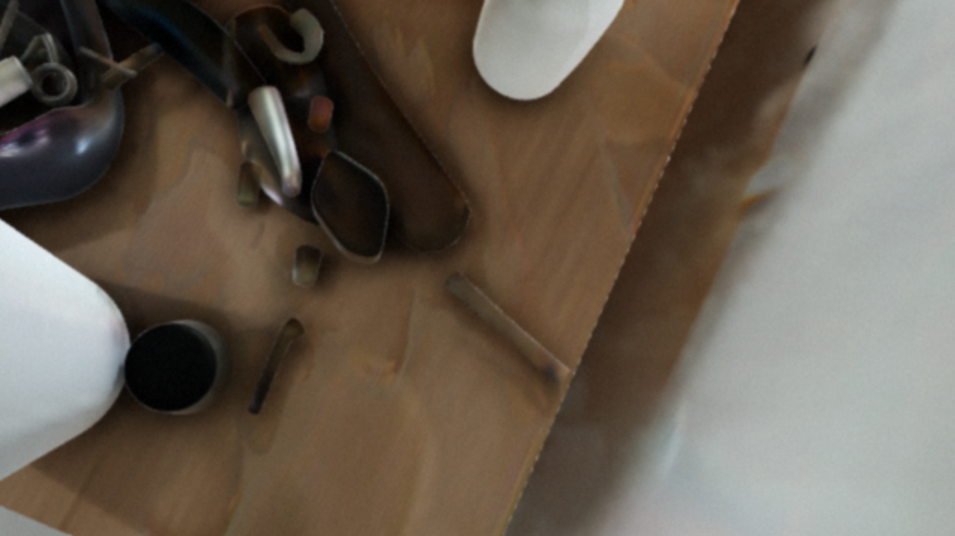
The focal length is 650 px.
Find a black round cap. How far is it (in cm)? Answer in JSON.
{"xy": [195, 361], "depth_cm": 18.9}
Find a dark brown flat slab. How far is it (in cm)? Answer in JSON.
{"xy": [373, 129], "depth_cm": 21.3}
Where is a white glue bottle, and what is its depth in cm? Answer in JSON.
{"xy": [517, 26], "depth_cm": 18.9}
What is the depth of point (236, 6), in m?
0.222
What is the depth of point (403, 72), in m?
0.229
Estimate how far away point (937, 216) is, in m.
0.173
